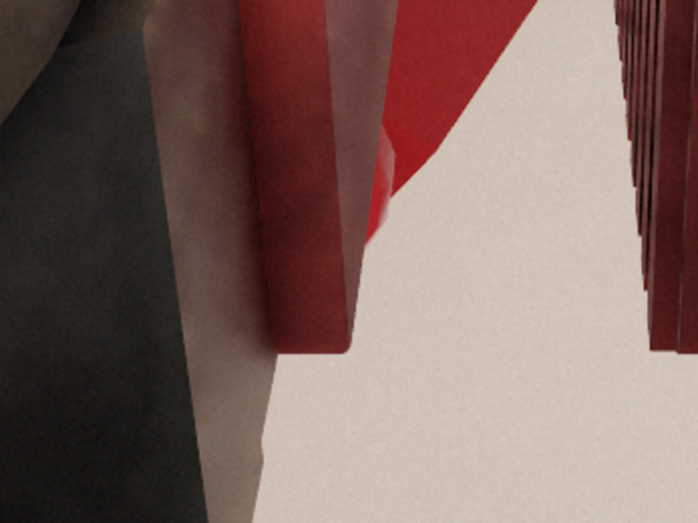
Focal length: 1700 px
What depth would a depth sensor at the camera report for the surface at (340,129)?
(1) 5.5 inches
(2) 2.6 inches
(3) 25.2 inches
(4) 11.8 inches
-> 2
What distance separates the surface at (163,334) from the surface at (340,129)?
(1) 1.2 inches
(2) 0.7 inches
-> 2
Tell me how far into the scene the surface at (302,115) sits, measured from the camera.
(1) 4.1 inches
(2) 2.5 inches
-> 2
Please report the distance between the lens and the surface at (67,361).
(1) 2.0 inches
(2) 4.3 inches
(3) 2.9 inches
-> 1
What is the direct line distance between the surface at (252,457) and the surface at (67,361)?
(1) 0.6 inches
(2) 2.4 inches
(3) 4.9 inches
(4) 1.2 inches
-> 1
What's the range from the camera to the surface at (268,342)?
(1) 2.7 inches
(2) 1.8 inches
-> 1
